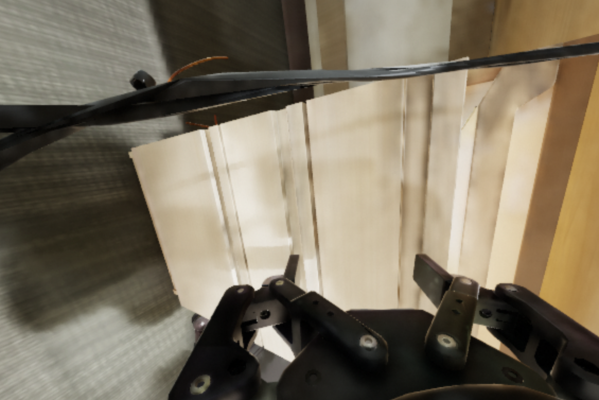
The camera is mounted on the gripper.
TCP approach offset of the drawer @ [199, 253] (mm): 227
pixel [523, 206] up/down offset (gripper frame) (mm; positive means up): 40
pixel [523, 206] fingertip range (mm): 152
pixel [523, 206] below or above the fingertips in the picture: above
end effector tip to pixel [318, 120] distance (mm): 143
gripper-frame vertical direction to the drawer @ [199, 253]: down
